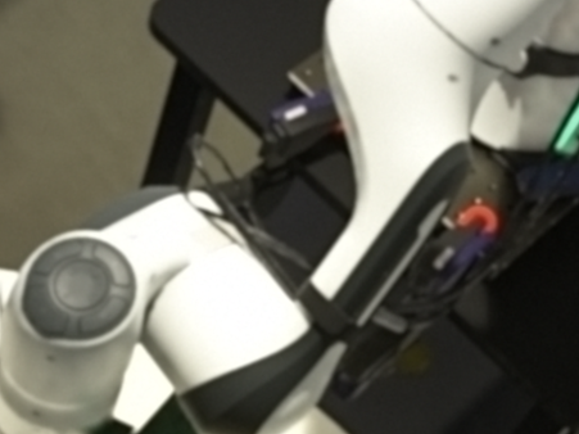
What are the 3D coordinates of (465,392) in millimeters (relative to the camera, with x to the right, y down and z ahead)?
(217, 216, 2180)

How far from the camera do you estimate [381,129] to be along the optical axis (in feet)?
3.521

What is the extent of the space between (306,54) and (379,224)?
2.219 ft

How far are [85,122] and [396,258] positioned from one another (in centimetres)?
151.5

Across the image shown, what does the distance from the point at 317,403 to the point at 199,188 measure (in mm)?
549

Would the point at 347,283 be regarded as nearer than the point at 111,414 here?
Yes

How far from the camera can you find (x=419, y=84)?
106.0cm

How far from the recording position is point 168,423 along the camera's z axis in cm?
123.8

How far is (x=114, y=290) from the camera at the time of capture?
108.6cm

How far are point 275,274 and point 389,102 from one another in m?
0.166

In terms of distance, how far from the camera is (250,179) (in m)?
1.690

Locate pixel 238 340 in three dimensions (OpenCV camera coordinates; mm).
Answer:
(-32, 78, 1126)

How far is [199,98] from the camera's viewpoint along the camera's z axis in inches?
72.45

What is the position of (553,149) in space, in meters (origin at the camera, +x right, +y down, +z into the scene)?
(0.203, -0.052, 1.352)

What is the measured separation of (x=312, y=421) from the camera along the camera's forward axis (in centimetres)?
158.9

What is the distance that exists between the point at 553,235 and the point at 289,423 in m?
0.618

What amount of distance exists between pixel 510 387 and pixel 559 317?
22.05 inches

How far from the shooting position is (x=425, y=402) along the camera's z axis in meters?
2.160

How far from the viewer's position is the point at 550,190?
1337 millimetres
